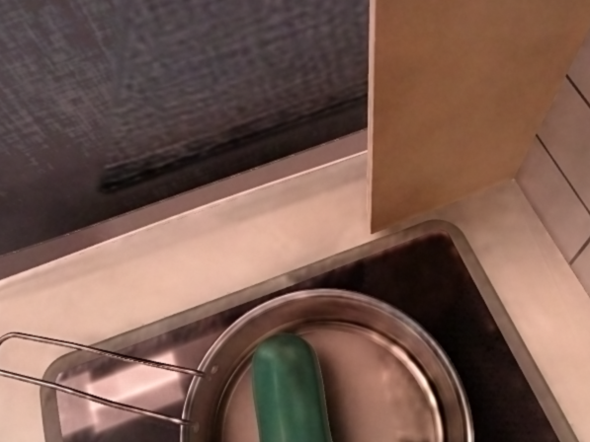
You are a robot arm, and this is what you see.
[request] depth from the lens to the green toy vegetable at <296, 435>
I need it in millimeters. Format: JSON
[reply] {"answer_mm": 191}
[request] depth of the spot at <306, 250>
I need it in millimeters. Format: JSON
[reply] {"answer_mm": 257}
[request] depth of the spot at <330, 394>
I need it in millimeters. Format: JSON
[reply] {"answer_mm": 222}
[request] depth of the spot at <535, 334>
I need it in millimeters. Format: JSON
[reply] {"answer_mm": 229}
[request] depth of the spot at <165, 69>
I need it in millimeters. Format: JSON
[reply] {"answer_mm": 299}
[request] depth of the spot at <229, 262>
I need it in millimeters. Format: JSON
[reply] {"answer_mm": 259}
